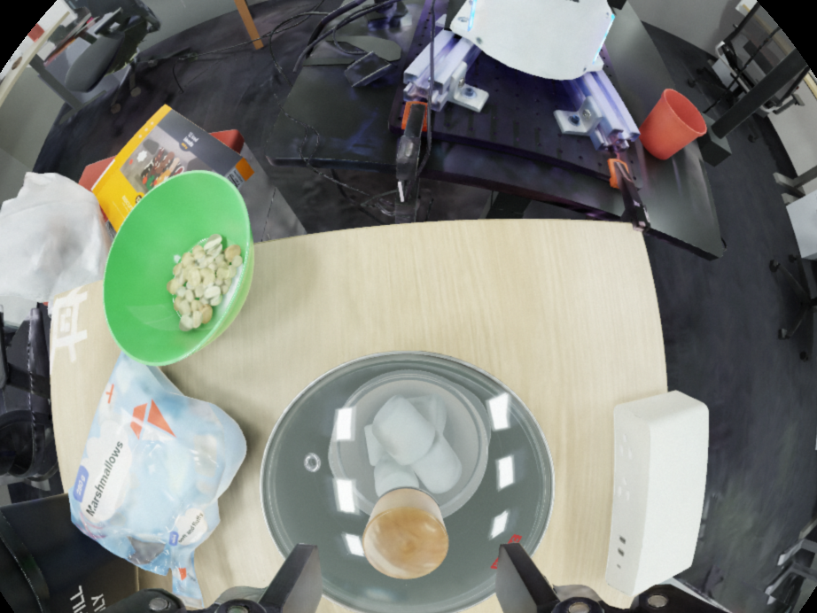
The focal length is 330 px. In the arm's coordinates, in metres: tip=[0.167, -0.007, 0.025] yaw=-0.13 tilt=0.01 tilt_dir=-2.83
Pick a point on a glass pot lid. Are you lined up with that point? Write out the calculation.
Glass pot lid: at (440, 504)
Spot straight below the gripper: (407, 535)
Gap right in the image ≈ 0.016 m
Gap up in the image ≈ 0.001 m
Image right, in the arm's axes = (cos(yaw), sin(yaw)) = (cos(-0.13), sin(-0.13)) = (0.992, -0.130)
Image up, in the arm's axes = (-sin(yaw), cos(yaw)) = (0.130, 0.992)
Move = gap right × image right + gap up × image up = 0.016 × (0.992, -0.130) + 0.001 × (0.130, 0.992) = (0.016, -0.001) m
New position = tip + move = (0.167, -0.007) + (0.016, -0.001) = (0.183, -0.008) m
Distance to move = √(0.016² + (-0.001)²) = 0.016 m
Lined up (within 0.02 m)? 0.016 < 0.02, so yes
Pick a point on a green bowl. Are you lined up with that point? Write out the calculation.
Green bowl: at (146, 263)
Spot straight below the gripper: (407, 535)
Gap right in the image ≈ -0.244 m
Gap up in the image ≈ 0.160 m
Image right, in the arm's axes = (cos(yaw), sin(yaw)) = (cos(-0.13), sin(-0.13)) = (0.992, -0.130)
Image up, in the arm's axes = (-sin(yaw), cos(yaw)) = (0.130, 0.992)
Move = gap right × image right + gap up × image up = -0.244 × (0.992, -0.130) + 0.160 × (0.130, 0.992) = (-0.221, 0.190) m
New position = tip + move = (0.167, -0.007) + (-0.221, 0.190) = (-0.054, 0.183) m
Distance to move = √((-0.221)² + 0.190²) = 0.291 m
Lined up (within 0.02 m)? 0.291 ≥ 0.02, so no
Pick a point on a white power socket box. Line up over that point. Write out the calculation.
White power socket box: at (648, 529)
Spot straight below the gripper: (407, 535)
Gap right in the image ≈ 0.192 m
Gap up in the image ≈ -0.068 m
Image right, in the arm's axes = (cos(yaw), sin(yaw)) = (cos(-0.13), sin(-0.13)) = (0.992, -0.130)
Image up, in the arm's axes = (-sin(yaw), cos(yaw)) = (0.130, 0.992)
Move = gap right × image right + gap up × image up = 0.192 × (0.992, -0.130) + (-0.068) × (0.130, 0.992) = (0.182, -0.092) m
New position = tip + move = (0.167, -0.007) + (0.182, -0.092) = (0.349, -0.099) m
Distance to move = √(0.182² + (-0.092)²) = 0.204 m
Lined up before moving (within 0.02 m)? 0.204 ≥ 0.02, so no
